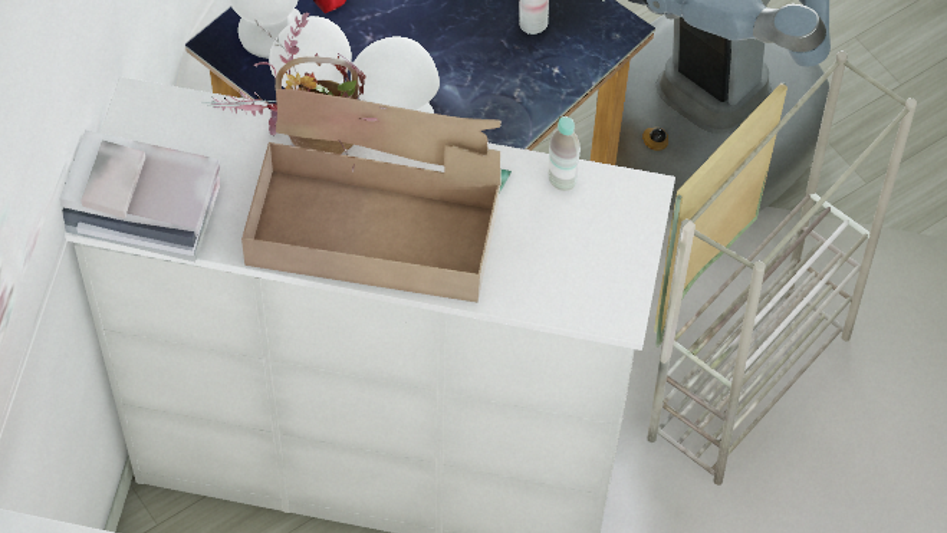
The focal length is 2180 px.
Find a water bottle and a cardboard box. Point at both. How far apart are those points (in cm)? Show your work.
Water bottle: at (558, 165), depth ≈ 442.7 cm
Cardboard box: at (456, 220), depth ≈ 447.3 cm
Gap across the image ≈ 23.3 cm
Depth gap = 447.3 - 442.7 = 4.6 cm
Distance = √(gap across the image² + depth gap²) = √(23.3² + 4.6²) = 23.7 cm
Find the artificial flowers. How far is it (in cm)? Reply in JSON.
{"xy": [275, 108], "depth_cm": 446.2}
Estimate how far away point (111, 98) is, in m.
4.636
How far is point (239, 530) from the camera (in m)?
5.406
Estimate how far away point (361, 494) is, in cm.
524.8
